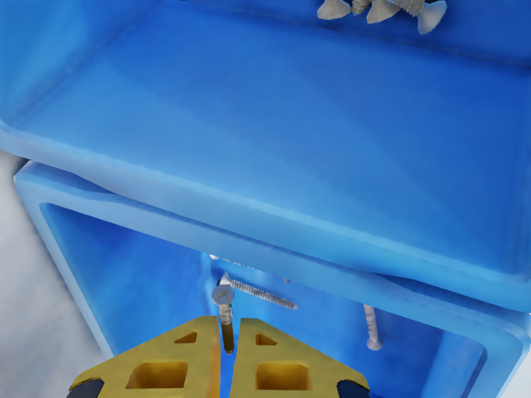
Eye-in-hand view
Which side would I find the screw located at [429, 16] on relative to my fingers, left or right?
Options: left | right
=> right
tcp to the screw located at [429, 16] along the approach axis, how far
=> 0.9 centimeters
